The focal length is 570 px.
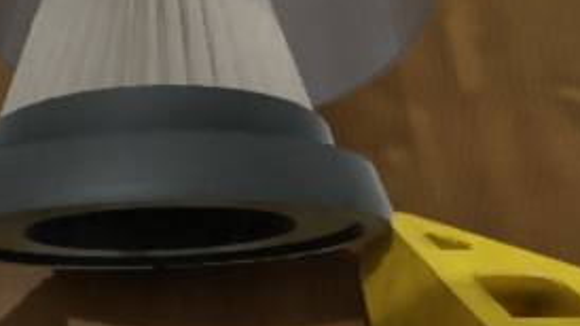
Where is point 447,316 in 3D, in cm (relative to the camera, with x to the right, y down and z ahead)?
(1.8, 1.9, 7.7)

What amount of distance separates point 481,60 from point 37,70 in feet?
0.388

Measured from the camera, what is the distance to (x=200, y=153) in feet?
0.199

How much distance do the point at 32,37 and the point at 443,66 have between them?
0.355 feet

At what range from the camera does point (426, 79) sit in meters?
0.154

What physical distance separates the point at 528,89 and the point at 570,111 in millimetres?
11

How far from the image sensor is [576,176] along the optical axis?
0.152m

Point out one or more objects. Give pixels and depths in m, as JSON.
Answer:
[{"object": "beige pleated filter", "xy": [210, 157], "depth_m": 0.061}]

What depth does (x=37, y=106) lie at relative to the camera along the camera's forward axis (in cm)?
6.9

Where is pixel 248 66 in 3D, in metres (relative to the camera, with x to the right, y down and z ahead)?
(-0.006, -0.014, 0.079)

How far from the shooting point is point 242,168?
0.062 m

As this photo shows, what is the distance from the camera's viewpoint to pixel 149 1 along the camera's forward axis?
8.0 centimetres

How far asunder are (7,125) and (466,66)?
12.1 centimetres

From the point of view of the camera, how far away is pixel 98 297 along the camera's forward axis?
12.4cm

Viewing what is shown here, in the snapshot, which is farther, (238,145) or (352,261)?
(352,261)

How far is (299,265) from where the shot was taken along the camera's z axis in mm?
134
